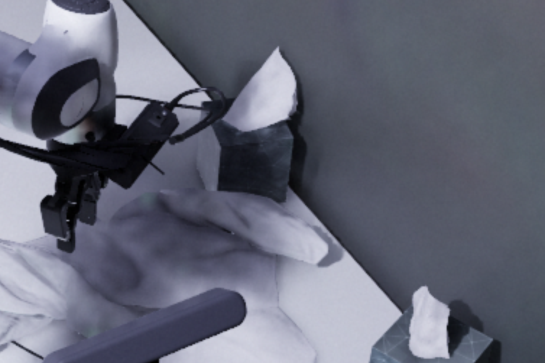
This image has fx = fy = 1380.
The real width of the tissue at (260, 93) is roughly 0.11 m.
